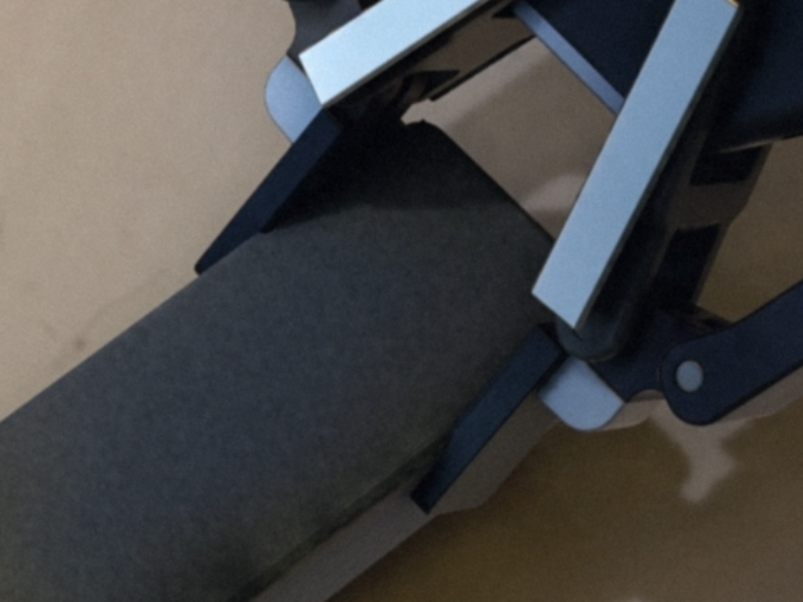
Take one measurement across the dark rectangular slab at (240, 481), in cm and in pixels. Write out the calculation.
Actual span ≈ 5.5 cm
Edge pixels: (127, 327), (327, 599)
Span in the image = √((327 - 127)² + (599 - 327)²) = 338 px
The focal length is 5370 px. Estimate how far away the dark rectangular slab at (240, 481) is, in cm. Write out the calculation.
Distance = focal length × actual span / span in the image = 5370 × 5.5 / 338 = 87.4 cm
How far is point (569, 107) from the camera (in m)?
0.950
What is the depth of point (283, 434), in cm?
86.5
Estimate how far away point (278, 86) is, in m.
0.884
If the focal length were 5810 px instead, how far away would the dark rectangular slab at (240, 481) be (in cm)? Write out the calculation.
Distance = focal length × actual span / span in the image = 5810 × 5.5 / 338 = 94.5 cm
